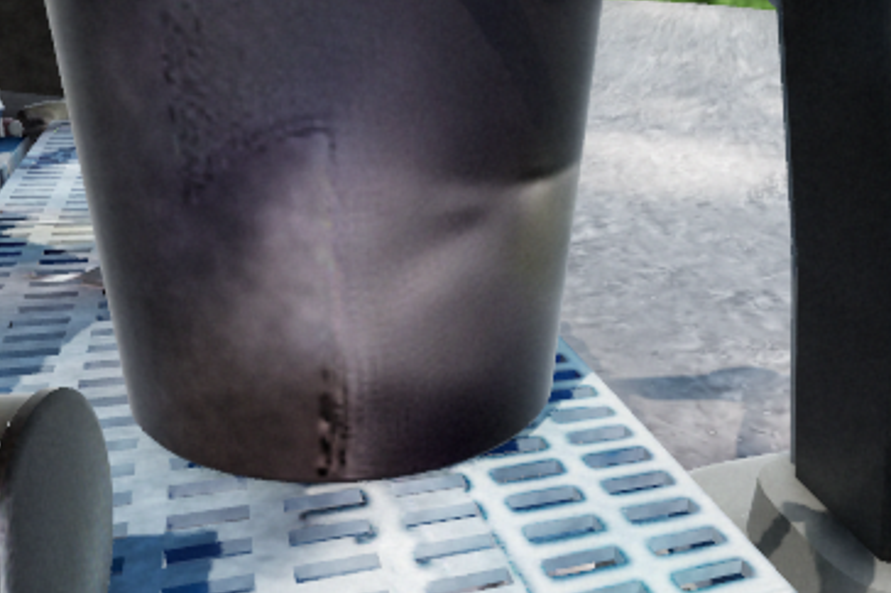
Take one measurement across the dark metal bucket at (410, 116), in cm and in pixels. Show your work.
Real size ≈ 16.3 cm
Opposite edges: (83, 190), (572, 221)
Size in pixels = √((572 - 83)² + (221 - 190)²) = 490 px
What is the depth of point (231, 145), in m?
0.293
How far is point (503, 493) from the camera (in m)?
0.347
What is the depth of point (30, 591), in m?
0.214
